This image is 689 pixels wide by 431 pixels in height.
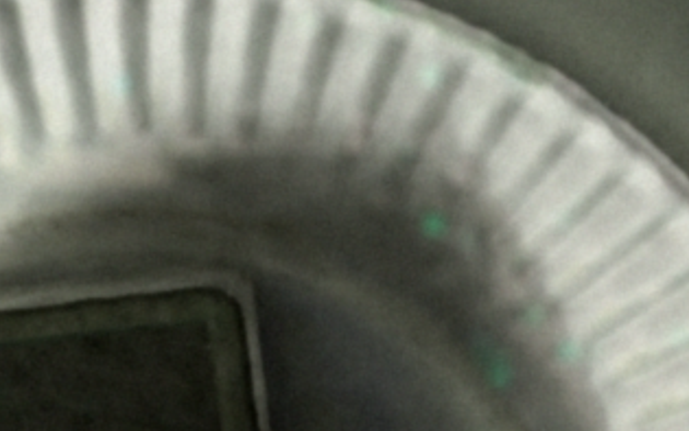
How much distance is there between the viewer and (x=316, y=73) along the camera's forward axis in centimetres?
23.7

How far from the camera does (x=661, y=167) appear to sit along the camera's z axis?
0.774 ft

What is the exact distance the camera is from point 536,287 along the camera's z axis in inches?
9.75

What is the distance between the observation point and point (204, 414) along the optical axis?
224mm

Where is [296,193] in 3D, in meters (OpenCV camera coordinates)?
(-0.007, -0.003, 0.250)

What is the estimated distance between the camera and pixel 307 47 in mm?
235

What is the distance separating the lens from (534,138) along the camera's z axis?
9.32 inches

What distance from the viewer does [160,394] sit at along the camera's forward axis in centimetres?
22.4

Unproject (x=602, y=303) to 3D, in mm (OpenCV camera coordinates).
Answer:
(37, 13, 244)

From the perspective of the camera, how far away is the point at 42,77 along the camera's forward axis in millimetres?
237

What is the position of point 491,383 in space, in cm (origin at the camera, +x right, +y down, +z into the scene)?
(2.2, 2.6, 25.6)

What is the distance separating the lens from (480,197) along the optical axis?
243mm
